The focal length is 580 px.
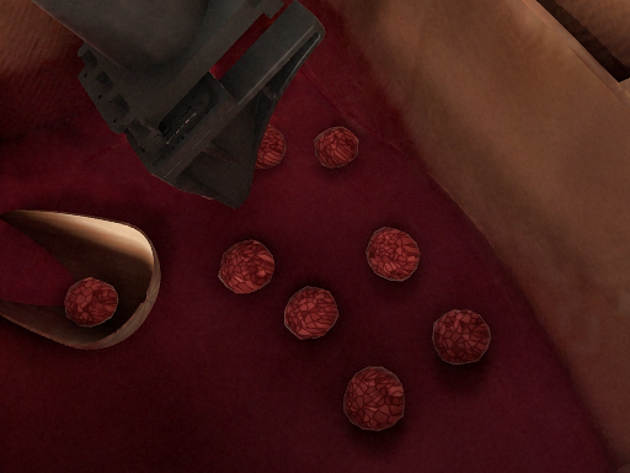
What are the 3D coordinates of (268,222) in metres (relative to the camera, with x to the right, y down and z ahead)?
(-0.027, -0.008, 0.347)

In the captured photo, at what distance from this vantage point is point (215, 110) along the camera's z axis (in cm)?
25.3

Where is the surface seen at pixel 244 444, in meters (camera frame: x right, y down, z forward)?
(-0.035, 0.103, 0.289)

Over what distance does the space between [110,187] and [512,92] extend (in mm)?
256

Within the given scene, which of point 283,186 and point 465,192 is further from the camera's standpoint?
point 283,186

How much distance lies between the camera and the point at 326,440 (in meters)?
0.283

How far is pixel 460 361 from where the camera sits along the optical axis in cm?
27.7

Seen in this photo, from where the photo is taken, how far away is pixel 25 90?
0.379 meters

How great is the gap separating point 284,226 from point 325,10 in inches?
5.55

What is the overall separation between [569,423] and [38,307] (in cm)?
29.2

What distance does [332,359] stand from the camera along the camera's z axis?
0.987 ft

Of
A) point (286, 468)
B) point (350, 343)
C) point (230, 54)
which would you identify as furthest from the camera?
point (230, 54)

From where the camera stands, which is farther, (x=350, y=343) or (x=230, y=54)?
(x=230, y=54)

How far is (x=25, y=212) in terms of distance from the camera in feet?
1.167

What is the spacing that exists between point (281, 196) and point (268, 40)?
0.113m

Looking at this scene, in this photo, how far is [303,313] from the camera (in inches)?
11.66

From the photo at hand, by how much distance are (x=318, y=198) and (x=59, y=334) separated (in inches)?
6.37

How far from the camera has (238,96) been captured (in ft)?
0.849

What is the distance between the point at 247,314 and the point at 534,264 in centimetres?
15.3

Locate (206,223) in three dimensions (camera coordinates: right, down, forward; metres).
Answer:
(-0.067, -0.008, 0.357)

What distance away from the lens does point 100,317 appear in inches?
12.62

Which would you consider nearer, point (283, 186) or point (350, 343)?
point (350, 343)

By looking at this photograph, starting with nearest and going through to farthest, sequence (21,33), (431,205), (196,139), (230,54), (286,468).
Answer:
(196,139) < (286,468) < (431,205) < (21,33) < (230,54)
